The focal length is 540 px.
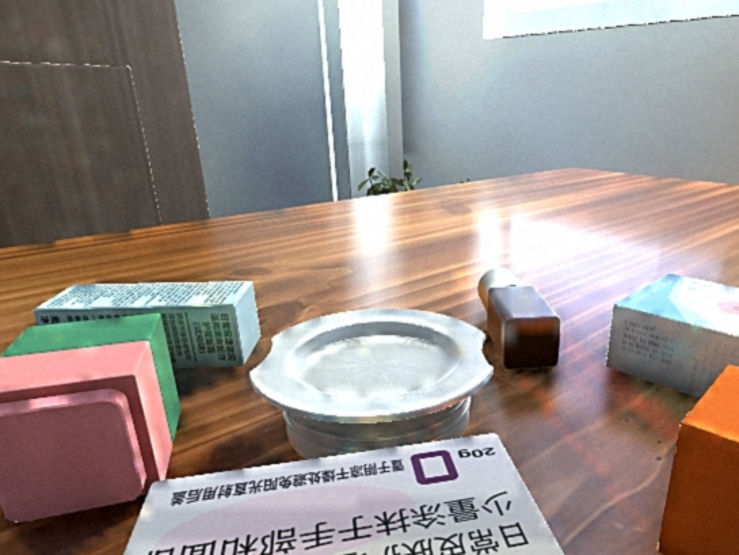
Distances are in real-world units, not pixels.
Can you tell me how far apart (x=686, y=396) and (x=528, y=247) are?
18.4 centimetres

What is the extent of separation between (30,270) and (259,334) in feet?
0.585

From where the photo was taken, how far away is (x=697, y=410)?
95 millimetres

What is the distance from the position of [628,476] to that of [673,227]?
0.994 feet

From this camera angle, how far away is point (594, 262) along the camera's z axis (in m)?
0.295

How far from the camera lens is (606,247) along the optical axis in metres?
0.324

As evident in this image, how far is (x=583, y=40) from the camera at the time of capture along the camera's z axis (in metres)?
1.234

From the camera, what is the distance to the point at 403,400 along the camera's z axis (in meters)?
0.125

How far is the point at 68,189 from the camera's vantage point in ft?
4.327

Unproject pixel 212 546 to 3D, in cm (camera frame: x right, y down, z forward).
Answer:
(-1.6, 2.8, 5.7)

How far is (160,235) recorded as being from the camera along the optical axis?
15.71 inches

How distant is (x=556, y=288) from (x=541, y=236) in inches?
4.21

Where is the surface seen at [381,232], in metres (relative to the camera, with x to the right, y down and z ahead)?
(0.012, -0.030, 0.384)

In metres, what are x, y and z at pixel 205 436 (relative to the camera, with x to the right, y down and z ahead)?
(-0.044, 0.045, 0.157)

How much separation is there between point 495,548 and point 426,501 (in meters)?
0.010

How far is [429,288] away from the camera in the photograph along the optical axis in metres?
0.267

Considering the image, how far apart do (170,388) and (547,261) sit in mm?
216

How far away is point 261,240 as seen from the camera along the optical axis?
1.227 feet
